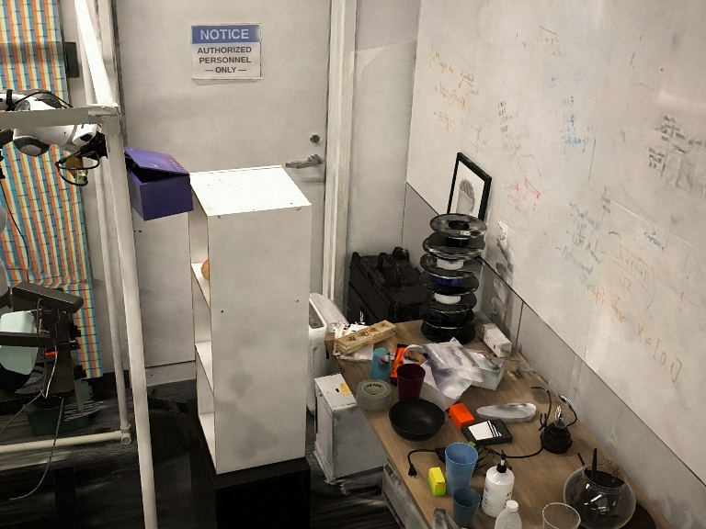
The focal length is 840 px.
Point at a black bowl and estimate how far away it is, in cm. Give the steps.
Pixel: (406, 422)
Edge pixels: (389, 420), (444, 420)
Apparent span = 444 − 389 = 55 px
Real span ≈ 16.6 cm
Depth = focal length × real span / apparent span = 840 × 16.6 / 55 = 253.5 cm
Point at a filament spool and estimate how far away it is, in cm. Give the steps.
Pixel: (438, 287)
Edge pixels: (420, 280), (477, 284)
Apparent span = √((477 − 420)² + (284 − 280)²) = 57 px
Real span ≈ 20.3 cm
Depth = focal length × real span / apparent span = 840 × 20.3 / 57 = 299.2 cm
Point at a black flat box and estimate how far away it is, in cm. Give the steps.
Pixel: (480, 431)
Edge pixels: (464, 435), (508, 430)
Apparent span = √((508 − 464)² + (435 − 430)²) = 44 px
Real span ≈ 13.6 cm
Depth = focal length × real span / apparent span = 840 × 13.6 / 44 = 259.6 cm
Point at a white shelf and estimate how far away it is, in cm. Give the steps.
Pixel: (234, 349)
Edge pixels: (247, 168), (261, 465)
Apparent span = √((261 − 247)² + (465 − 168)²) = 297 px
Real span ≈ 95.8 cm
Depth = focal length × real span / apparent span = 840 × 95.8 / 297 = 270.9 cm
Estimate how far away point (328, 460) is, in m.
3.390
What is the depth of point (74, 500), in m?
3.063
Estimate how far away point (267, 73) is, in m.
3.518
